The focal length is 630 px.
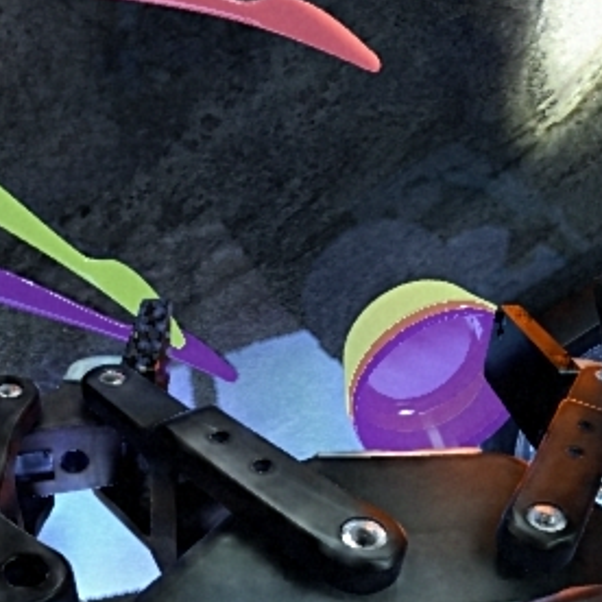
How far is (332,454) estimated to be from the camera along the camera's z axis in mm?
102

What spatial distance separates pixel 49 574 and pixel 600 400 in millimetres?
102

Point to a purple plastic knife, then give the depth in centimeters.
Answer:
[62, 310], 35.3 centimeters

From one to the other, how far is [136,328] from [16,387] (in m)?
0.036

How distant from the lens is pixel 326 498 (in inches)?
3.17

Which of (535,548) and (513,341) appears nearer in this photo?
(535,548)

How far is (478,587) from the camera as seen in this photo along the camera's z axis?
74 mm

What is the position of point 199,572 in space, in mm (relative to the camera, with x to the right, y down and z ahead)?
(-12, 34, 74)

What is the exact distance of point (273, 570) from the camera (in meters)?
0.076

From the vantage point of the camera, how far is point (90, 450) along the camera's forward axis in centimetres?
10.8

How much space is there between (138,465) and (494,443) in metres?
0.392

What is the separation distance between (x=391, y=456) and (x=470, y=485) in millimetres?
14

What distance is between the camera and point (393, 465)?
9.8 centimetres

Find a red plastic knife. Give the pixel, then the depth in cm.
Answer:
(299, 25), 30.6 cm

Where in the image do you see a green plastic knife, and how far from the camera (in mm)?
(110, 278), 351 mm

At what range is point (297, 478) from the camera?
84 millimetres

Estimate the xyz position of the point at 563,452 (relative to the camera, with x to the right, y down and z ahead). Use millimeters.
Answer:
(42, 24, 92)

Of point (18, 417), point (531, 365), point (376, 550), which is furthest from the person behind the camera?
point (531, 365)

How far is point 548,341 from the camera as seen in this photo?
145 millimetres

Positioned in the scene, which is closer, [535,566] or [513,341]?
[535,566]
